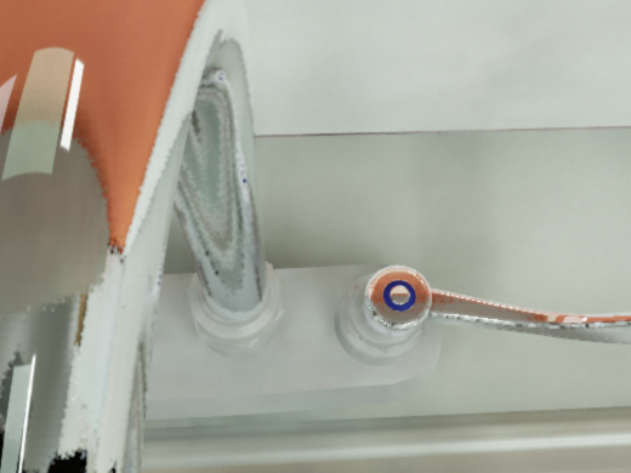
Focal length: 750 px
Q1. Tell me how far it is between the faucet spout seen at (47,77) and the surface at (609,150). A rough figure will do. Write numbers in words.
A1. thirty-one centimetres

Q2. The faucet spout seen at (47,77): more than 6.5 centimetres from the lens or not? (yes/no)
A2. no

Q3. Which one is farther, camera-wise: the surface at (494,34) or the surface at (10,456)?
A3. the surface at (494,34)

